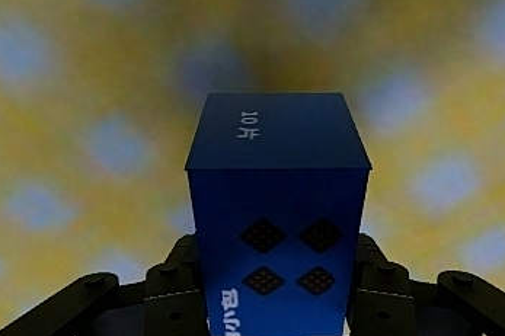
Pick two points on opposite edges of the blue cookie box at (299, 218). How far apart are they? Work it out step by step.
Physical size: about 4.5 cm
Edge pixels: (193, 218), (362, 218)
Apparent size = 362 - 193 = 169 px
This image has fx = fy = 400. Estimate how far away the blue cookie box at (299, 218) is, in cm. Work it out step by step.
Distance from the camera = focal length * physical size / apparent size = 400 * 4.5 / 169 = 10.7 cm
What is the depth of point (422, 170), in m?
0.193
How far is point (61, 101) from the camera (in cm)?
17.3
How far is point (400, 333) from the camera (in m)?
0.075
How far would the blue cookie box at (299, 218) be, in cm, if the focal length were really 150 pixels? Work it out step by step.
Distance from the camera = focal length * physical size / apparent size = 150 * 4.5 / 169 = 4.0 cm
